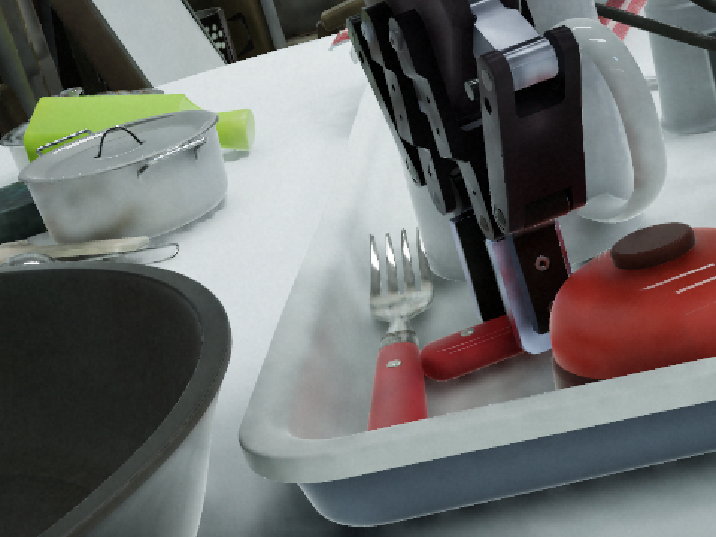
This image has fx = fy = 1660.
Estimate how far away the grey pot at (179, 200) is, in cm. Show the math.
Physical size ≈ 8.8 cm
Edge pixels: (44, 222), (223, 163)
Size in the image = √((223 − 44)² + (222 − 163)²) = 188 px
Depth = focal length × physical size / size in the image = 1660 × 8.8 / 188 = 77.7 cm
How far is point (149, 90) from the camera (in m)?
0.99
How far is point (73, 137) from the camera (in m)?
0.88
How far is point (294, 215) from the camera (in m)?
0.75
